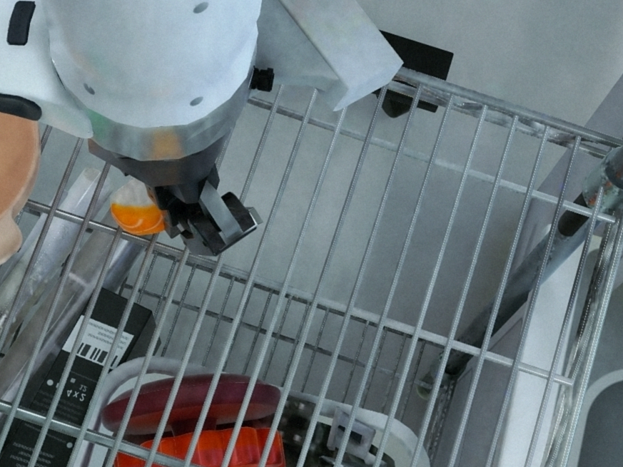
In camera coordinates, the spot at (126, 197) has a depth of 32.0 inches.
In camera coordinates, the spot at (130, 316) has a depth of 51.0 inches.
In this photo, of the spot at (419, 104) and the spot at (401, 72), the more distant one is the spot at (419, 104).
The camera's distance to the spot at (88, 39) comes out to 20.9 inches.
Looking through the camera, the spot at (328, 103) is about 26.6 inches away.
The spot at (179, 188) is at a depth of 28.1 inches.
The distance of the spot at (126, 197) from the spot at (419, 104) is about 31.3 inches.
